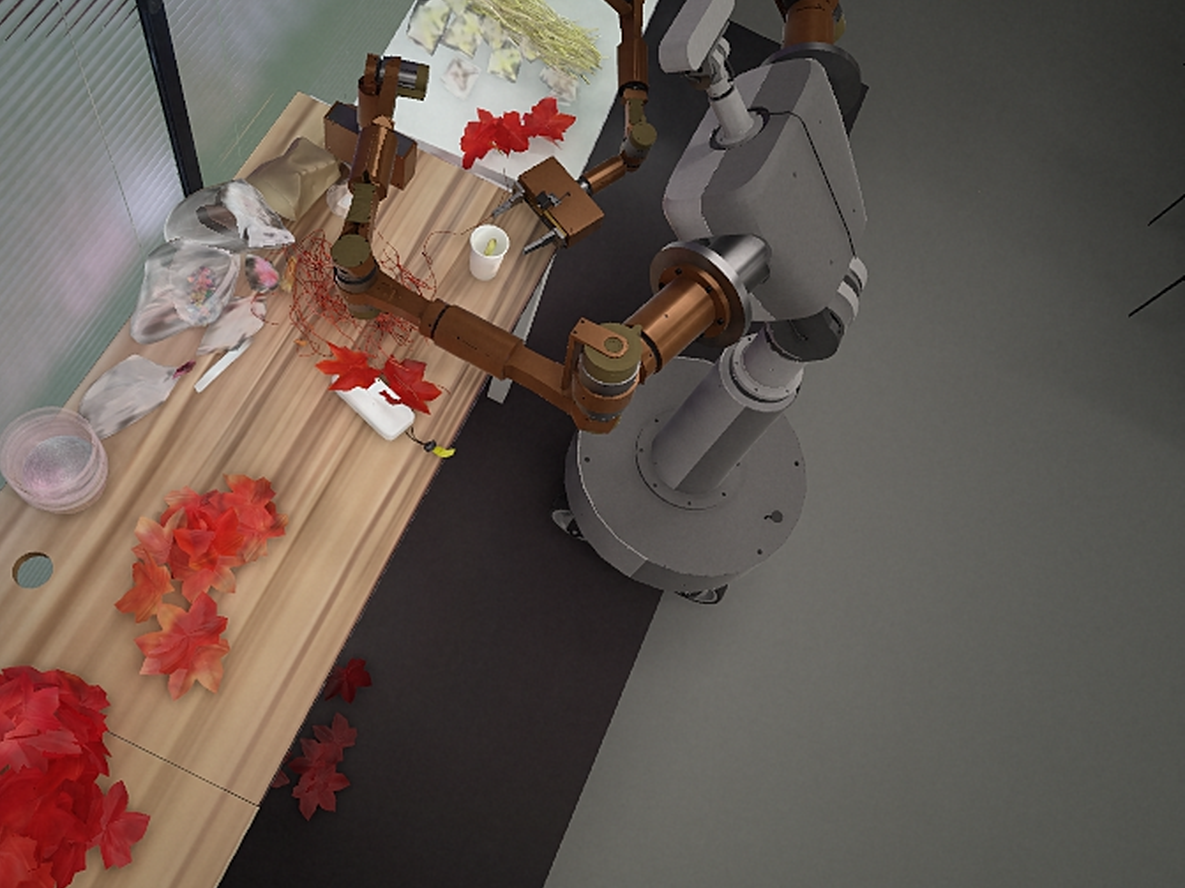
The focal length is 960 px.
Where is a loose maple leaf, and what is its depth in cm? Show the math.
Pixel: (159, 585)
Endpoints: (127, 612), (161, 566)
Apparent size = sqrt((161 - 127)^2 + (612 - 566)^2) = 57 px
Physical size: about 8.7 cm
Distance = focal length * physical size / apparent size = 960 * 8.7 / 57 = 146.5 cm
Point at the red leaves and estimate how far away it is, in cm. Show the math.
Pixel: (313, 772)
Endpoints: (313, 811), (326, 725)
Apparent size = sqrt((326 - 313)^2 + (811 - 725)^2) = 87 px
Physical size: about 18.4 cm
Distance = focal length * physical size / apparent size = 960 * 18.4 / 87 = 203.0 cm
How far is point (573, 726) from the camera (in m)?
2.266
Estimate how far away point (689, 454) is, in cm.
200.6
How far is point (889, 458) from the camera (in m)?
2.669
